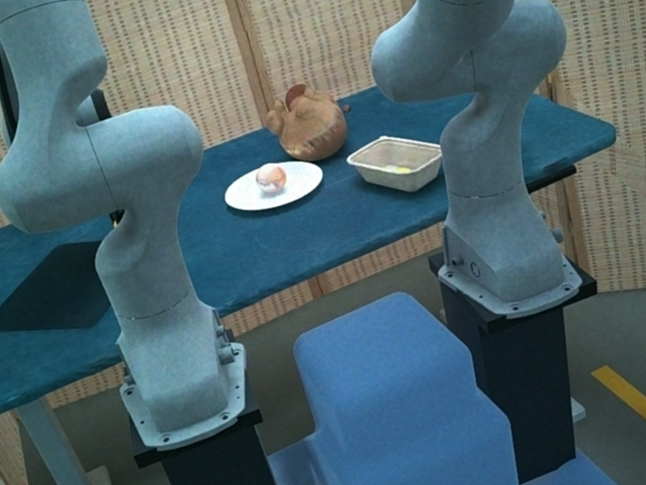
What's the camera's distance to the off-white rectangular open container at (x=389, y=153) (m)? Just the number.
1.60
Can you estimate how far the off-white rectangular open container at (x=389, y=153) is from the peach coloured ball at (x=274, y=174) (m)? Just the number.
0.24
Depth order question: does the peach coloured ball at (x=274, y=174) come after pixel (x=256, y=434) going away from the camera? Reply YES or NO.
YES
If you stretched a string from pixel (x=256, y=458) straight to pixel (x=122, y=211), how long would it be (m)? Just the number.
0.59
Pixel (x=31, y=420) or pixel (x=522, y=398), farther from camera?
pixel (x=31, y=420)
